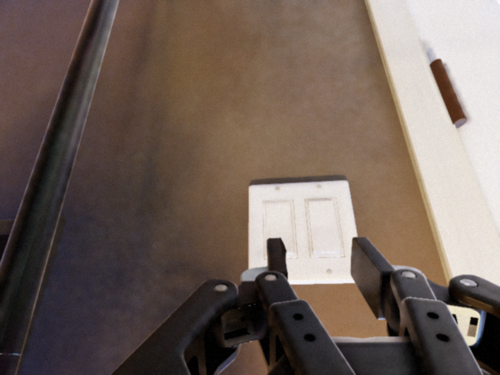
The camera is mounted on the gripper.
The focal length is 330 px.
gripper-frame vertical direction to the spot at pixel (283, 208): down
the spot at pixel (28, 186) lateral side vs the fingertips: left
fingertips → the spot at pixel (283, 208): 19 centimetres
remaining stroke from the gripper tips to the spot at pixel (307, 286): 13 centimetres
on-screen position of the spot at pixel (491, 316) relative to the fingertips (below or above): below
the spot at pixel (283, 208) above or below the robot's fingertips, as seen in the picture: above
